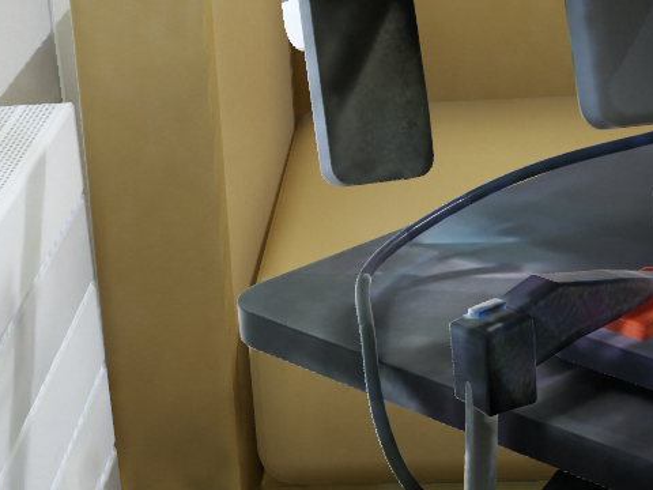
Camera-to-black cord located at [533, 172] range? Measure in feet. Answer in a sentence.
It's roughly 2.8 ft from the lens.
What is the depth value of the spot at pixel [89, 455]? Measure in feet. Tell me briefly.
5.2 ft, roughly.
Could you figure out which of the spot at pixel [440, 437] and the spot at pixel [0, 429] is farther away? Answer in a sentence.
The spot at pixel [440, 437] is the more distant one.
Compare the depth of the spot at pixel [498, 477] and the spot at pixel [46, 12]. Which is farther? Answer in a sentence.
The spot at pixel [46, 12] is the farther one.
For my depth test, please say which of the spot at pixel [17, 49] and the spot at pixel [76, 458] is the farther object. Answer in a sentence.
The spot at pixel [17, 49] is more distant.
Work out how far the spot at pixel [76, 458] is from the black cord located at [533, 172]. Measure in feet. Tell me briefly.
Roughly 2.5 ft in a straight line.
